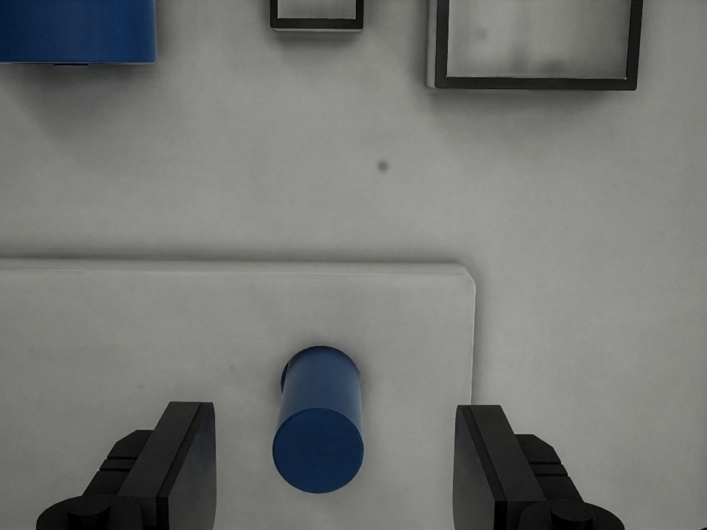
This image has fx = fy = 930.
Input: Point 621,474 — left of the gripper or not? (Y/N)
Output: N.
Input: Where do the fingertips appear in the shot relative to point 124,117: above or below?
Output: Below.
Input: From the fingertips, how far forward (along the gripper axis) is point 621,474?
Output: 6.1 cm.
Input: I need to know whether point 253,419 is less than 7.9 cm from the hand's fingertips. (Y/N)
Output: Y.
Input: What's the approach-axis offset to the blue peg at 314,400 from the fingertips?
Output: 1.5 cm.
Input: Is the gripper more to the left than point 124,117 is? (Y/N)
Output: N.
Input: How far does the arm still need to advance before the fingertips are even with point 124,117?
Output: 6.2 cm.
